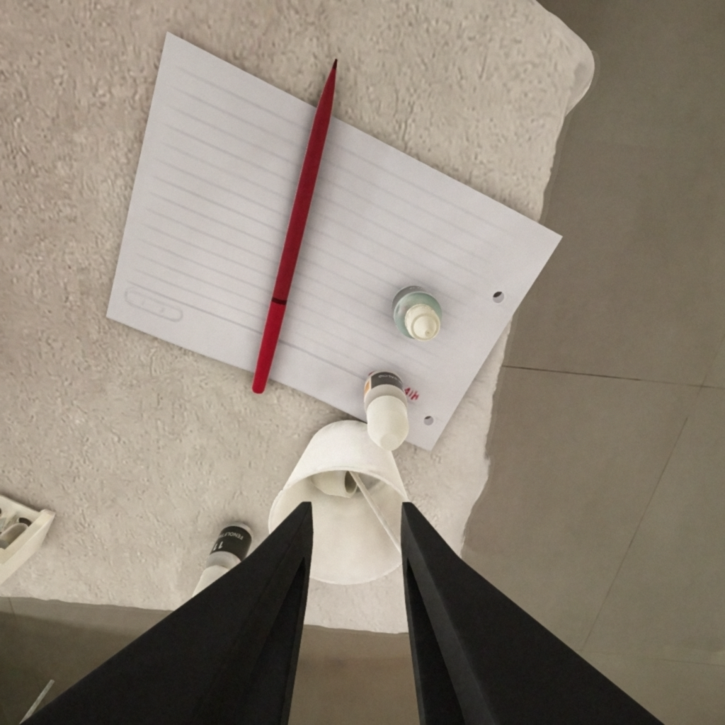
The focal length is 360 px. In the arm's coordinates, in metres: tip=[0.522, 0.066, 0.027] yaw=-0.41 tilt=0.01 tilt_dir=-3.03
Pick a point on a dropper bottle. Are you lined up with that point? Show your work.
Dropper bottle: pixel (411, 310)
Where the gripper would land: (362, 385)
Offset right in the picture ≈ 0.022 m
Offset up in the picture ≈ 0.050 m
Picture right, in the arm's axes = (cos(yaw), sin(yaw)) = (cos(-0.41), sin(-0.41)) = (0.917, -0.399)
Picture up, in the arm's axes = (-sin(yaw), cos(yaw)) = (0.399, 0.917)
Move = offset right × picture right + offset up × picture up = 0.022 × (0.917, -0.399) + 0.050 × (0.399, 0.917) = (0.040, 0.037) m
New position = tip + move = (0.522, 0.066) + (0.040, 0.037) = (0.562, 0.103) m
Distance to move = √(0.040² + 0.037²) = 0.054 m
Lined up (within 0.02 m)? 0.054 ≥ 0.02, so no
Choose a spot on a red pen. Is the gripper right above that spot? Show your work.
Red pen: pixel (315, 144)
Where the gripper would land: (362, 385)
Offset right in the picture ≈ -0.021 m
Offset up in the picture ≈ 0.118 m
Picture right, in the arm's axes = (cos(yaw), sin(yaw)) = (cos(-0.41), sin(-0.41)) = (0.917, -0.399)
Picture up, in the arm's axes = (-sin(yaw), cos(yaw)) = (0.399, 0.917)
Move = offset right × picture right + offset up × picture up = -0.021 × (0.917, -0.399) + 0.118 × (0.399, 0.917) = (0.028, 0.117) m
New position = tip + move = (0.522, 0.066) + (0.028, 0.117) = (0.550, 0.183) m
Distance to move = √(0.028² + 0.117²) = 0.120 m
Lined up (within 0.02 m)? 0.120 ≥ 0.02, so no
